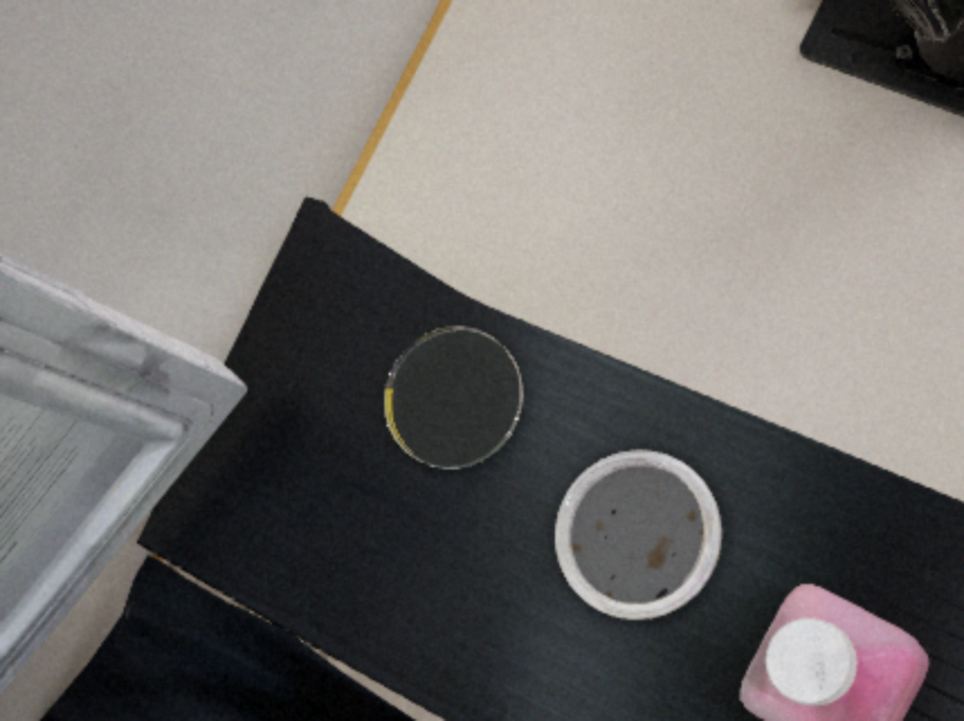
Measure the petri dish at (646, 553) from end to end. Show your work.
Physical size ≈ 10.3 cm
Edges: (638, 449), (638, 619)
Size in the image = 619 - 449 = 170 px
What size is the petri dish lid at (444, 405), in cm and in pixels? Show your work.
Physical size ≈ 9.1 cm
Edges: (402, 448), (503, 348)
Size in the image = sqrt((503 - 402)^2 + (448 - 348)^2) = 142 px
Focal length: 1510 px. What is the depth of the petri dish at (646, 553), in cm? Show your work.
Depth = focal length * physical size / size in the image = 1510 * 10.3 / 170 = 91.5 cm
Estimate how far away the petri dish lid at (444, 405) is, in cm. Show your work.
Depth = focal length * physical size / size in the image = 1510 * 9.1 / 142 = 96.8 cm
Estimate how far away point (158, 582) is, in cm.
99.7
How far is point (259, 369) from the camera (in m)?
1.010
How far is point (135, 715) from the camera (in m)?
0.984
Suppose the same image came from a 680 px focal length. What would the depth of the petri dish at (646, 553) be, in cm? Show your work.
Depth = focal length * physical size / size in the image = 680 * 10.3 / 170 = 41.2 cm
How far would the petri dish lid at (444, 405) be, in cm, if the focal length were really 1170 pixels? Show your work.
Depth = focal length * physical size / size in the image = 1170 * 9.1 / 142 = 75.0 cm
